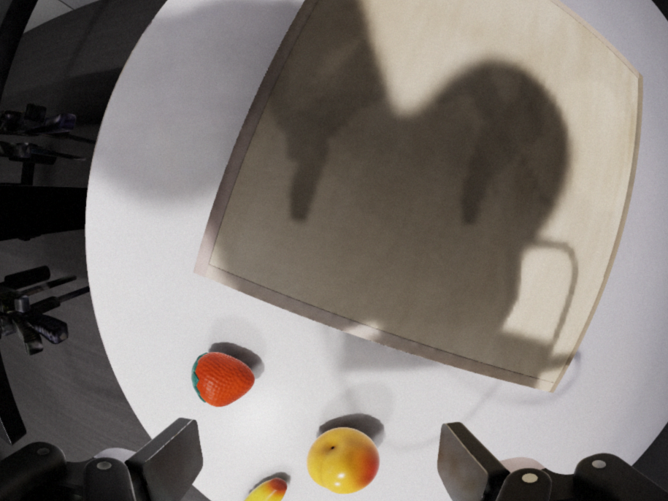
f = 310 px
depth of the wooden box at x=478, y=163
I need it in millimetres. About 160 millimeters from the camera.
Figure out whether the round fruit at x=355, y=461 or the spot at pixel x=108, y=265 is nearer the camera. The round fruit at x=355, y=461 is closer to the camera.
Check which of the spot at pixel x=558, y=20 and the yellow banana at x=271, y=495 is farther from the camera. The yellow banana at x=271, y=495 is the more distant one.
how far away is the wooden box at x=478, y=163 from the round fruit at x=355, y=461
I need it in millimetres. Best guess: 220 millimeters.
Given the spot at pixel x=544, y=196 and the spot at pixel x=221, y=299, return the one closer to the camera. Going with the spot at pixel x=544, y=196.
